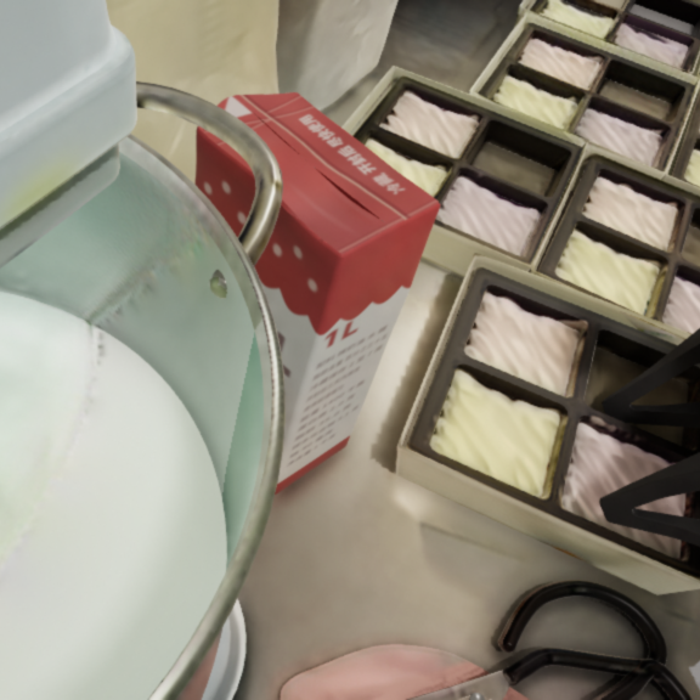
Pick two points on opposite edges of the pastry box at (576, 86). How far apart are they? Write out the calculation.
Real span ≈ 18.0 cm
Edges: (495, 54), (681, 129)
Span in the image = √((681 − 495)² + (129 − 54)²) = 201 px
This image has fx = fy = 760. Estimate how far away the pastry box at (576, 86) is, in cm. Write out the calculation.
Distance from the camera = focal length × real span / span in the image = 760 × 18.0 / 201 = 68.1 cm
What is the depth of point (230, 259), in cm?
21.1
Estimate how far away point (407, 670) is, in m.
0.384
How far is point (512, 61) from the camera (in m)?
0.706
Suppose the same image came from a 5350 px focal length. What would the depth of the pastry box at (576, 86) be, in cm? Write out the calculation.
Distance from the camera = focal length × real span / span in the image = 5350 × 18.0 / 201 = 479.1 cm
